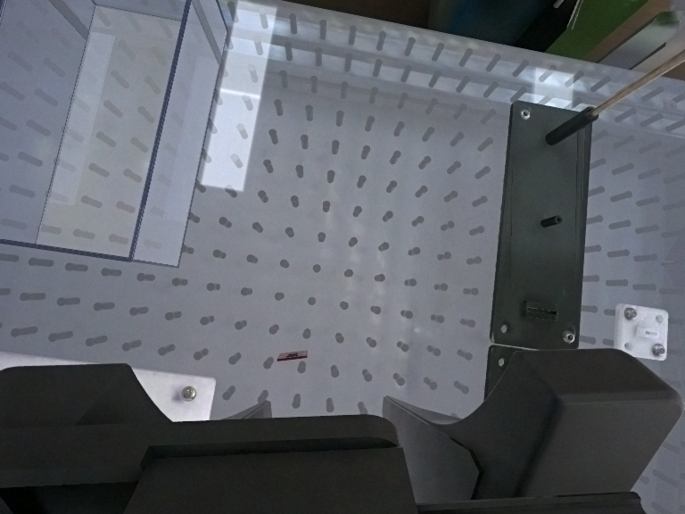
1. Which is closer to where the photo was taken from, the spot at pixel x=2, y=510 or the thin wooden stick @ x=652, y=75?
spot at pixel x=2, y=510
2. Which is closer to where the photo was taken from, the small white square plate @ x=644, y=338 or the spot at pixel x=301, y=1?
small white square plate @ x=644, y=338
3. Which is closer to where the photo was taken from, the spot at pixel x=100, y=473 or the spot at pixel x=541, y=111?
spot at pixel x=100, y=473
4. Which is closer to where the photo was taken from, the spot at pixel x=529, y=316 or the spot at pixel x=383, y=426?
spot at pixel x=383, y=426
